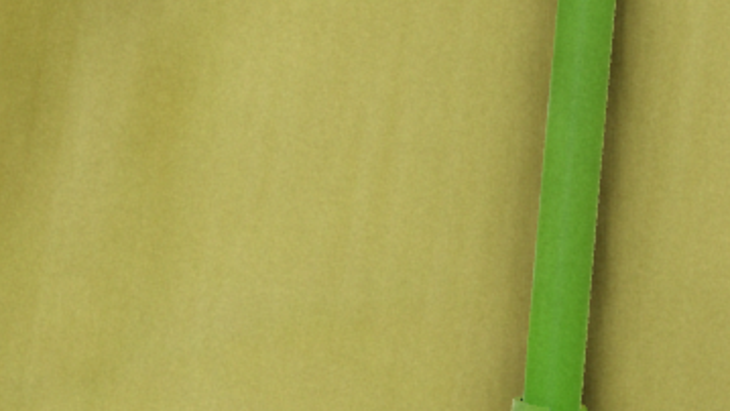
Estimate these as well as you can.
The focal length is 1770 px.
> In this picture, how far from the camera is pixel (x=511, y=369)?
16.7 cm.
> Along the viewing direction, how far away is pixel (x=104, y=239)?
18.1 cm.
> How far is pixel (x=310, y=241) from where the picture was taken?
17.4 cm.
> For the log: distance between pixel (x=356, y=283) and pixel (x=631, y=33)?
3.6 cm.
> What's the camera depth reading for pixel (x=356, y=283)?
17.2 cm.
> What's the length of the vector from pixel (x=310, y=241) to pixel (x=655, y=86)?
3.7 cm.
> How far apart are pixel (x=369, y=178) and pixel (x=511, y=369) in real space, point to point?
2.3 cm.
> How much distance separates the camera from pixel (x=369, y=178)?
17.2 cm.
